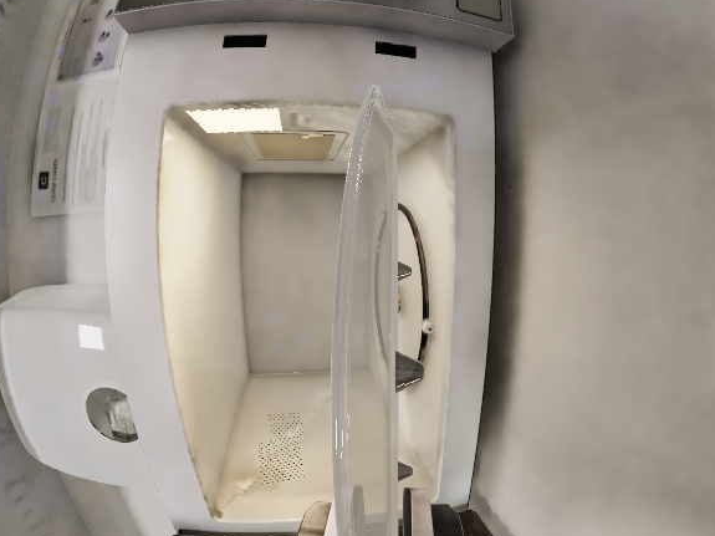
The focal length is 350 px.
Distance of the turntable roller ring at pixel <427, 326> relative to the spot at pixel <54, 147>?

Just about 592 mm.

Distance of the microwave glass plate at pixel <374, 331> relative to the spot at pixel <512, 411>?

Just about 195 mm.

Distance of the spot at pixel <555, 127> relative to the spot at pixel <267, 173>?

Just about 361 mm.

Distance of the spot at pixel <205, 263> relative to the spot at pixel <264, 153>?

Just about 116 mm.

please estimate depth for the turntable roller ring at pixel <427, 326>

244 mm.

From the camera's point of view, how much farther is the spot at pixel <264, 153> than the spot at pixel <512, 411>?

I'd say 107 mm.

